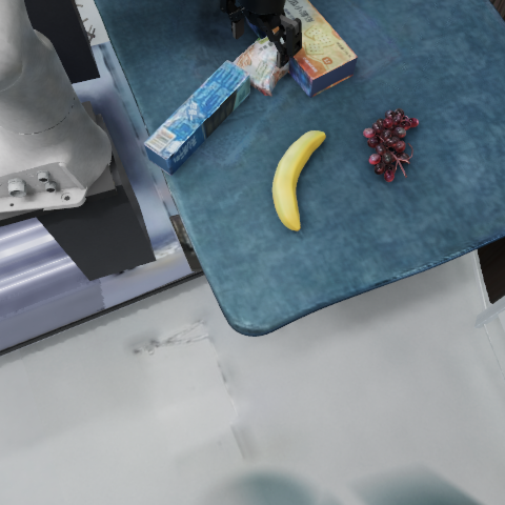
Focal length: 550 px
real length of the blue box near (225, 81) - 215 millimetres
the blue box near (225, 81) width (real) - 65 millimetres
the blue box near (225, 81) depth value - 901 millimetres
the yellow banana near (290, 220) to the blue box near (225, 81) dist - 258 millimetres
the yellow banana depth value - 849 millimetres
